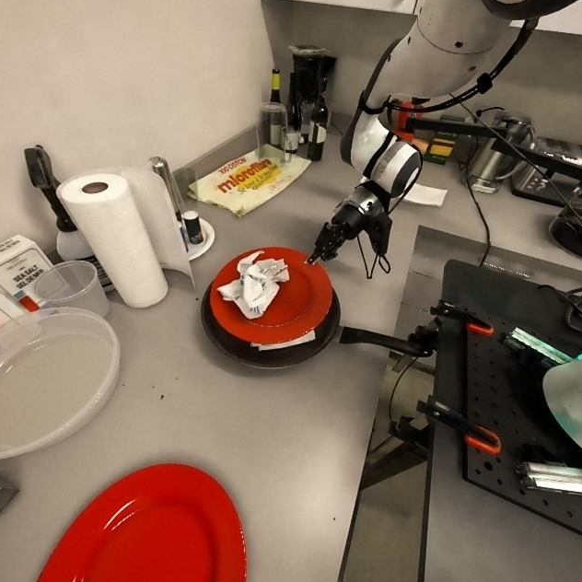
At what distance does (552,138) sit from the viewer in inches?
45.67

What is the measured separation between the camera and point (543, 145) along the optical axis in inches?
42.57

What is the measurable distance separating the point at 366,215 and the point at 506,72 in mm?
1060

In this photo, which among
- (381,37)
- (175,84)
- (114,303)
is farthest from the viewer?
(381,37)

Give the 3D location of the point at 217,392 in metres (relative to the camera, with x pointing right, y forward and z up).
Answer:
(-0.145, 0.545, -0.201)

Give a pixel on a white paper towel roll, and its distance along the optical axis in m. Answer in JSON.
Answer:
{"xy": [150, 235], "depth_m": 0.674}

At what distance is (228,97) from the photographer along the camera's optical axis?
3.396 feet

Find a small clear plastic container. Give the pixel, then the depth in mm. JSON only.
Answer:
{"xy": [74, 276], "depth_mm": 621}

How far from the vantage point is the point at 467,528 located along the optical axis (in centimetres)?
32.2

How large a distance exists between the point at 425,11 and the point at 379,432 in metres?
1.508

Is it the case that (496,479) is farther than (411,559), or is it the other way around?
(411,559)

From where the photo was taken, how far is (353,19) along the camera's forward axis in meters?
1.164

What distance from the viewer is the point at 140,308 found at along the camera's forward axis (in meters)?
0.664

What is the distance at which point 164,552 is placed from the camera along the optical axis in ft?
1.263

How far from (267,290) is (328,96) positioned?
1211 mm

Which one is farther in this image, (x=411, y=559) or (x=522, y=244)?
(x=411, y=559)

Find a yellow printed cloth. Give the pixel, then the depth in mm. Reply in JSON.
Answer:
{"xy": [237, 193], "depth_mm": 1020}

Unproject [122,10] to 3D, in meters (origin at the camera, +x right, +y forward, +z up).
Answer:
(-0.375, 0.615, 0.624)

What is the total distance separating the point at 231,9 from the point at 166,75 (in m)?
0.376

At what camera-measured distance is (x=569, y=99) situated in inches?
42.05
